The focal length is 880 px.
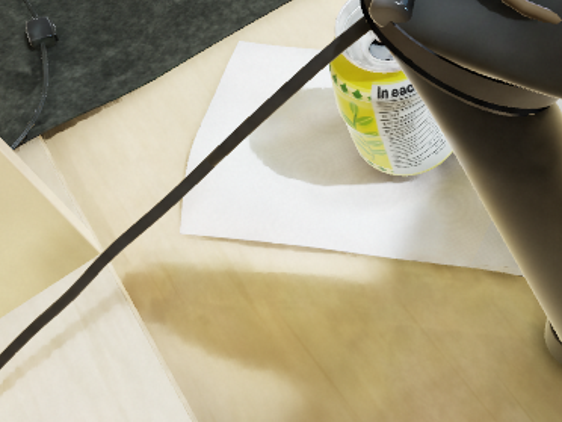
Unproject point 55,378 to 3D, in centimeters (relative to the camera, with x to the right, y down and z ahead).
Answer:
(-13.0, 9.7, 52.1)

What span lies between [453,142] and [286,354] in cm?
24.6

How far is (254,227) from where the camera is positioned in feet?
1.780

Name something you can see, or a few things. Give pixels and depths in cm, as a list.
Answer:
- black cable (361, 29): 27.1 cm

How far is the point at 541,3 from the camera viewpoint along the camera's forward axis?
237 millimetres

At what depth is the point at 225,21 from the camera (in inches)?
24.70

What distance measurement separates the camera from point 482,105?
10.67 inches

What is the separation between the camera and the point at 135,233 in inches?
13.22

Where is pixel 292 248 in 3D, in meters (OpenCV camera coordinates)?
(0.007, 0.023, 0.539)

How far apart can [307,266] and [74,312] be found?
142mm

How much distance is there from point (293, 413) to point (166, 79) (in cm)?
25.5

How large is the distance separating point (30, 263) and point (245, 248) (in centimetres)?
12.6

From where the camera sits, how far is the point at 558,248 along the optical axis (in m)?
0.342

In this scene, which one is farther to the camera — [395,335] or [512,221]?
[395,335]

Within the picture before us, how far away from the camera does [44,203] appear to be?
0.489m

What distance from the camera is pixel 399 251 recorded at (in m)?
0.518
